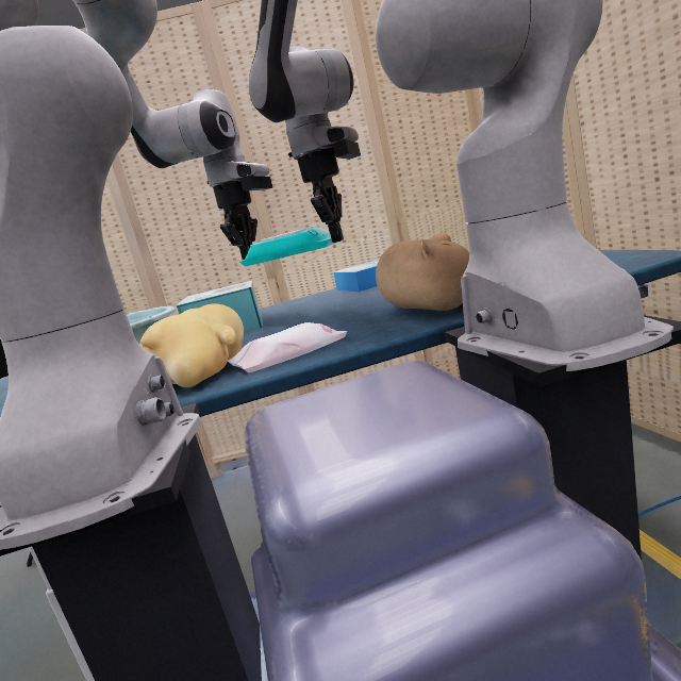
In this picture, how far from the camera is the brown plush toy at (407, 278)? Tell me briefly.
0.745 m from the camera.

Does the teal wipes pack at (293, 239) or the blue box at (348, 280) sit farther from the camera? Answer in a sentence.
The blue box is the more distant one.

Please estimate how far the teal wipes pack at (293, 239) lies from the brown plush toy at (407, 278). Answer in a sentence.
I get 0.293 m.

